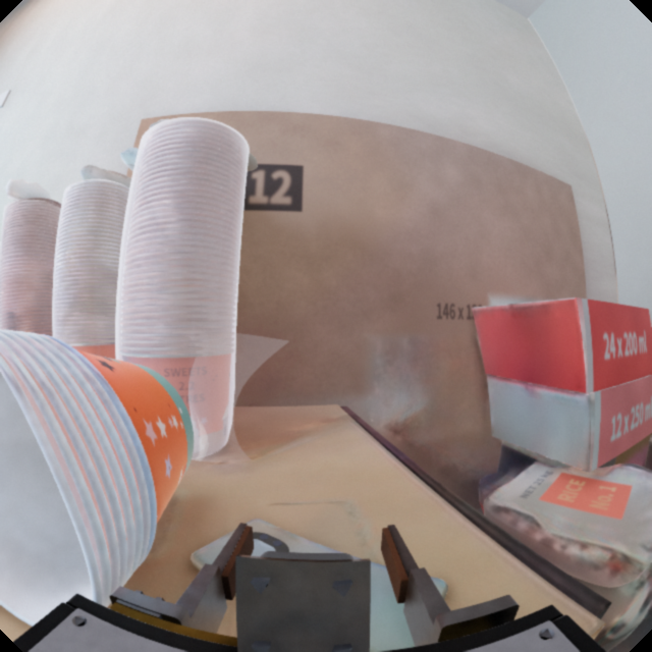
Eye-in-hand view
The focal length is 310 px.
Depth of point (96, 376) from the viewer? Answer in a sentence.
It's roughly 5.0 inches from the lens.
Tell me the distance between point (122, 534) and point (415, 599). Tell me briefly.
Roughly 4.8 inches in a straight line.
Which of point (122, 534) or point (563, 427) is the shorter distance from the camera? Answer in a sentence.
Point (122, 534) is nearer.
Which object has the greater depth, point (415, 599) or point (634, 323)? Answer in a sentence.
The farther one is point (634, 323).
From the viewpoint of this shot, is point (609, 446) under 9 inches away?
no
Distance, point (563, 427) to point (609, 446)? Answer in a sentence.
The distance is about 4.9 inches.
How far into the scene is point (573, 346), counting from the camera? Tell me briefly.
Estimated at 16.8 inches.
